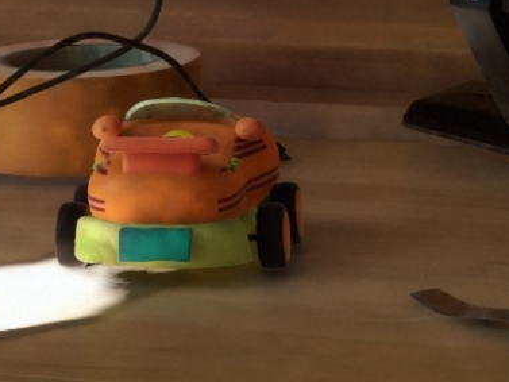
Edge to edge, how wide is the orange toy car at (177,164) (m)? Format: JSON
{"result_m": 0.09}
In this picture, how far from the camera is the orange toy car at (177,164) (m)? Format: JSON
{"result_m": 1.27}
